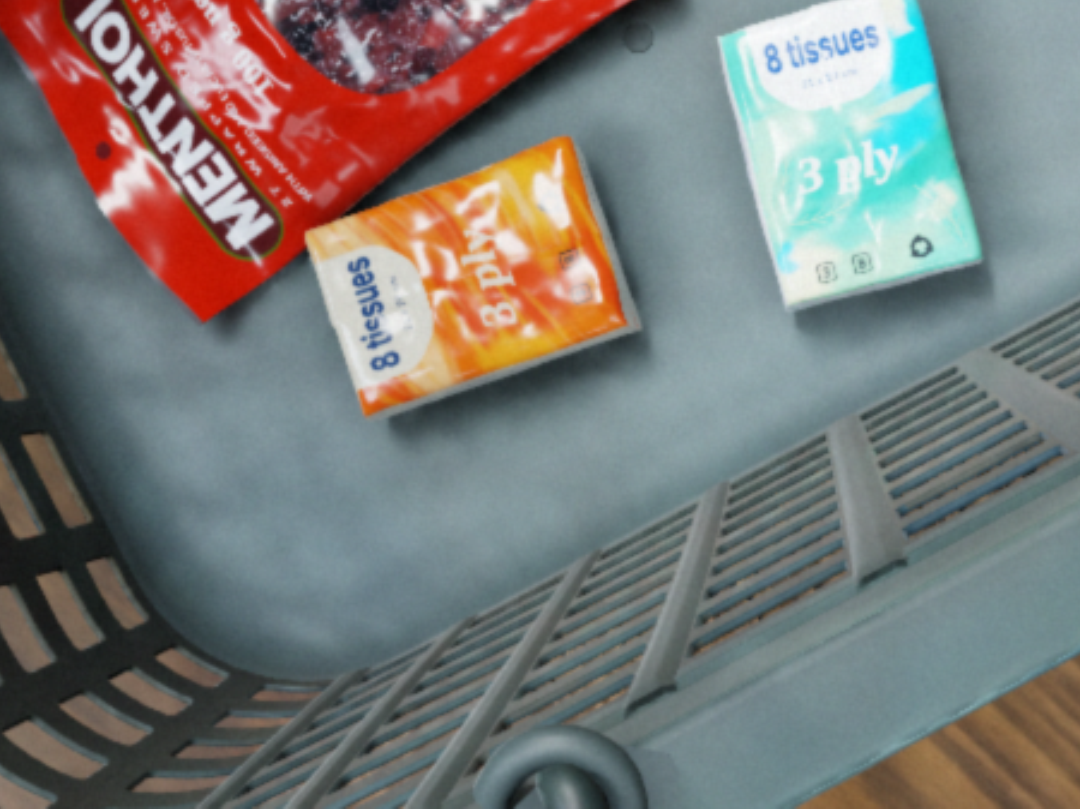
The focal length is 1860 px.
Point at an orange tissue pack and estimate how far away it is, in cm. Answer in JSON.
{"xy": [493, 296], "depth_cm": 46.2}
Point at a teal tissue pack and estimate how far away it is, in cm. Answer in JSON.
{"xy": [843, 222], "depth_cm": 45.8}
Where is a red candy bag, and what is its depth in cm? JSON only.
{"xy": [234, 34], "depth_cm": 47.1}
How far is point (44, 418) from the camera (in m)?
0.47
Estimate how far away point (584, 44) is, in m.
0.49
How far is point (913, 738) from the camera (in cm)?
23.2
